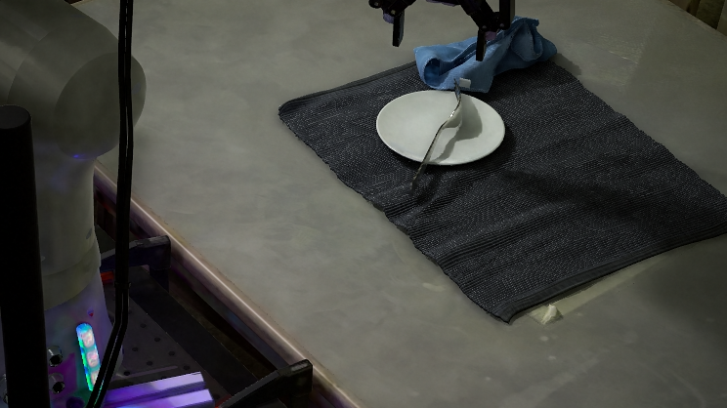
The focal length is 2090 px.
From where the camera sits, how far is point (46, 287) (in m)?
1.784

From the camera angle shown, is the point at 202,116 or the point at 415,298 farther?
the point at 202,116

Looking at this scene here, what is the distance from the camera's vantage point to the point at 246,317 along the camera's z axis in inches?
80.02

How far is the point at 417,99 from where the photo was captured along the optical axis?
7.562 ft

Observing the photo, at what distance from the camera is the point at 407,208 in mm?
2161

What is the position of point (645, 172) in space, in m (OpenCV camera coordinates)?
(0.301, -0.034, 2.231)

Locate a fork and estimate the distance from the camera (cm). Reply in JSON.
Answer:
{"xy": [456, 114], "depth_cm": 225.7}

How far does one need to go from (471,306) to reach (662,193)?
0.283 metres

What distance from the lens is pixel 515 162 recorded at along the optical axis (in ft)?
7.337

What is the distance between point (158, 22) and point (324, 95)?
9.76 inches

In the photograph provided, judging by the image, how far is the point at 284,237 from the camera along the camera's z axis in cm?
212.1

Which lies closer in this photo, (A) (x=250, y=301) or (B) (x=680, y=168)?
(A) (x=250, y=301)

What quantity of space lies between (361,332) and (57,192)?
15.76 inches

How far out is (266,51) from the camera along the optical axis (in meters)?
2.400

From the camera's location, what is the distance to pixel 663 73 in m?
2.393

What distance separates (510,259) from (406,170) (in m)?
0.182

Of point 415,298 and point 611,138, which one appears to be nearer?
point 415,298

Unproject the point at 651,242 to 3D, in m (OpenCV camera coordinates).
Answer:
(0.293, 0.039, 2.132)
